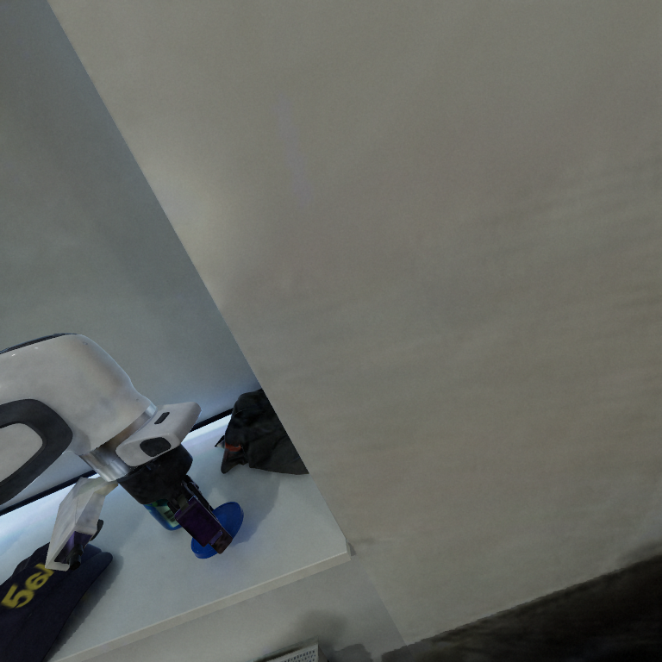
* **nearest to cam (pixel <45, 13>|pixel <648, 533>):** pixel <648, 533>
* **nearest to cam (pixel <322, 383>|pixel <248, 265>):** pixel <248, 265>
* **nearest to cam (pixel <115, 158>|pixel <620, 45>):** pixel <620, 45>
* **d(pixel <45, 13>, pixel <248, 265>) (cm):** 76.0
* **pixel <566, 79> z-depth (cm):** 23.1
